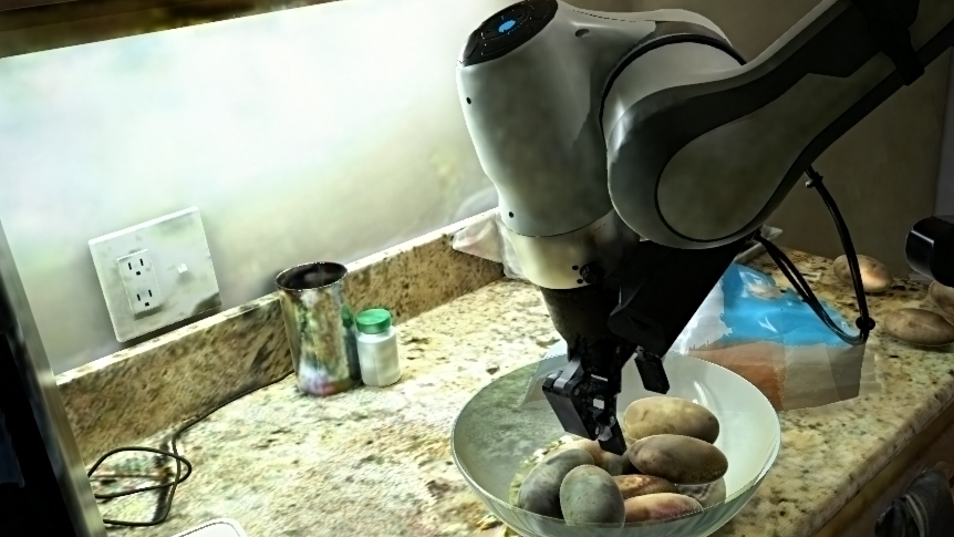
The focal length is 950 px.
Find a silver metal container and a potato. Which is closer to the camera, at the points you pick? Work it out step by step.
Silver metal container: at (314, 291), depth ≈ 107.0 cm
Potato: at (684, 465), depth ≈ 85.9 cm
Comparison: 85.9 < 107.0
Answer: potato
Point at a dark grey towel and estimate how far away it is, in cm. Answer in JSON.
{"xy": [923, 508], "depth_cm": 105.3}
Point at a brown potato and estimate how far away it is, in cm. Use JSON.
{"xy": [932, 332], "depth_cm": 113.3}
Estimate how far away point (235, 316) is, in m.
1.109
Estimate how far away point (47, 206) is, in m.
0.948
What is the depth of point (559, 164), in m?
0.587
